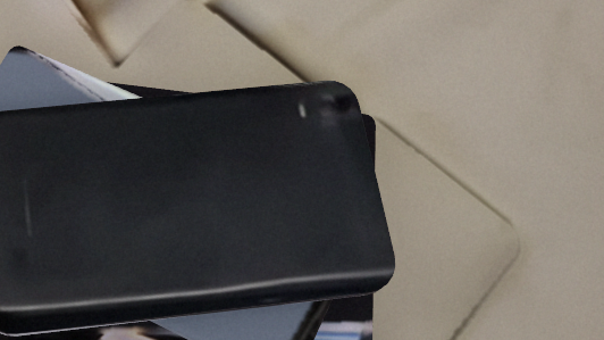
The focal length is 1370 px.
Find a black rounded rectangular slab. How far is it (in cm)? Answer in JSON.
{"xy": [184, 199], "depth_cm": 43.7}
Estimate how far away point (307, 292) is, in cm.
43.2
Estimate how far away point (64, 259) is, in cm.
42.8
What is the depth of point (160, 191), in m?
0.437
